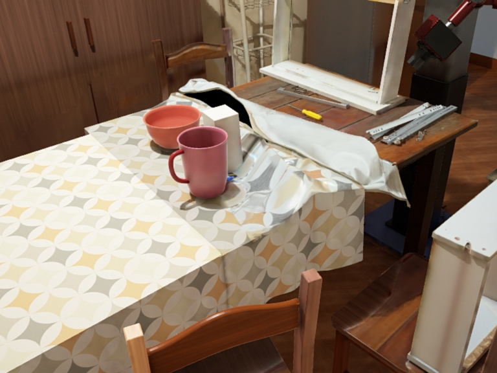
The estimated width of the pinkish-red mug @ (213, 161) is 0.15 meters.
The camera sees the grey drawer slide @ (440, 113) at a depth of 1.66 meters.
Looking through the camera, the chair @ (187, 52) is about 2.19 meters away.
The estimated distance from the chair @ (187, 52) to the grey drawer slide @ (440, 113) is 1.09 meters.
